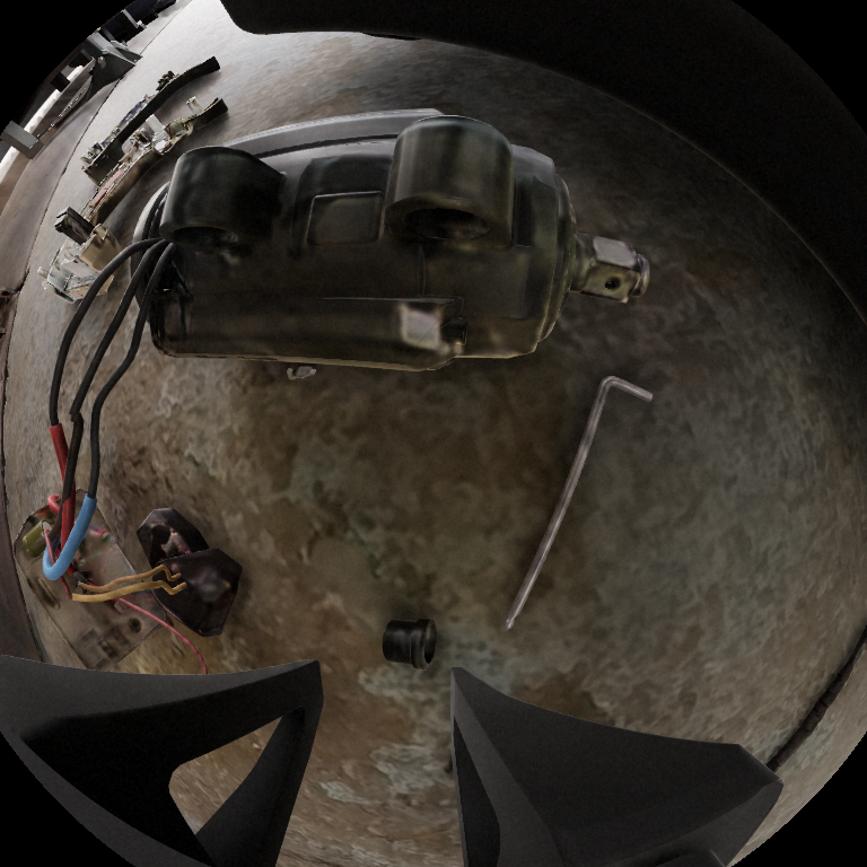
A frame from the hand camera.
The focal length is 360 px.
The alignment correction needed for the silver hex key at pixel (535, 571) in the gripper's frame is 0.043 metres right and 0.026 metres up.
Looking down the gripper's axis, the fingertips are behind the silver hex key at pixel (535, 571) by 0.021 metres.
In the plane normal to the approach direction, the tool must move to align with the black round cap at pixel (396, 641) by 0.002 metres right and 0.006 metres up.
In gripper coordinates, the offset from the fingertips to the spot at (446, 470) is 0.016 metres right, 0.057 metres up and 0.028 metres forward.
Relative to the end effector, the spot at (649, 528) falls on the right.
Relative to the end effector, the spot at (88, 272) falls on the left.
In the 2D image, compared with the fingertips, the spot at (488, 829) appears lower.
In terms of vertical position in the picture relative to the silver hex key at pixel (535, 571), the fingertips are further down.
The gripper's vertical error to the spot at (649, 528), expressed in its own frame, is 0.036 metres up.
